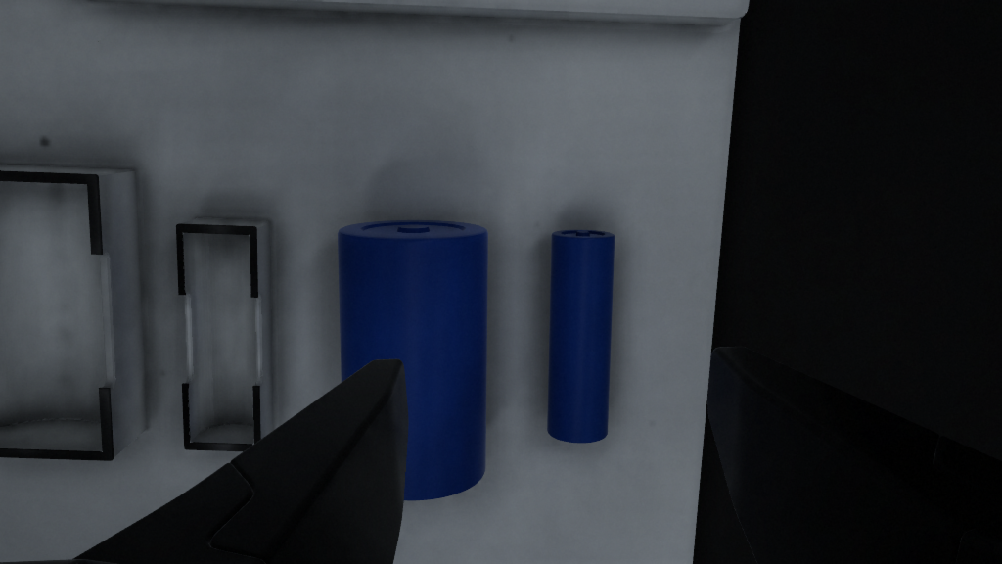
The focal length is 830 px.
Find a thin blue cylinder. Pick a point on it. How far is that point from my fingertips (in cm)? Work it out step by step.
Where the fingertips would meet: pixel (557, 390), depth ≈ 11.3 cm
Thin blue cylinder: pixel (589, 338), depth ≈ 19.2 cm
Ahead = object depth − fingertip depth = 19.2 − 11.3 = 7.9 cm
Right of the fingertips ≈ 1.3 cm
Down from the fingertips ≈ -0.2 cm
Straight-line distance = √(ahead² + right² + down²) = √(7.9² + 1.3² + (-0.2)²) = 8.0 cm
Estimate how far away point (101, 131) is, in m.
0.197
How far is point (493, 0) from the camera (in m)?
0.179
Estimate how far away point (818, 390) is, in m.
0.091
